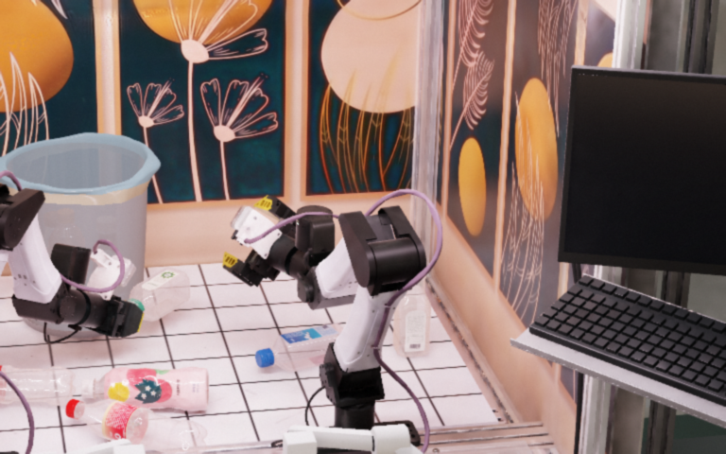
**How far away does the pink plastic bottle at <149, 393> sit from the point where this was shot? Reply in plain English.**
Somewhere near 2.9 metres.

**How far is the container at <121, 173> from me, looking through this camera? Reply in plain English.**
It's roughly 3.3 metres from the lens.

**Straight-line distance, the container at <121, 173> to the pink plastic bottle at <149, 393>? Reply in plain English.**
roughly 0.5 metres

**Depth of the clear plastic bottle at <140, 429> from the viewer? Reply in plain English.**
Somewhere near 2.8 metres.

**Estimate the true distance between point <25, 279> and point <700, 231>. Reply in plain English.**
About 1.1 metres apart.

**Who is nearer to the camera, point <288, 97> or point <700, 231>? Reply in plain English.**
Pretty sure it's point <700, 231>.

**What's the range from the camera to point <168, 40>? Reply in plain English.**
Somewhere near 3.4 metres.

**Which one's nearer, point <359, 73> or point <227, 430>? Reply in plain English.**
Point <227, 430> is closer to the camera.

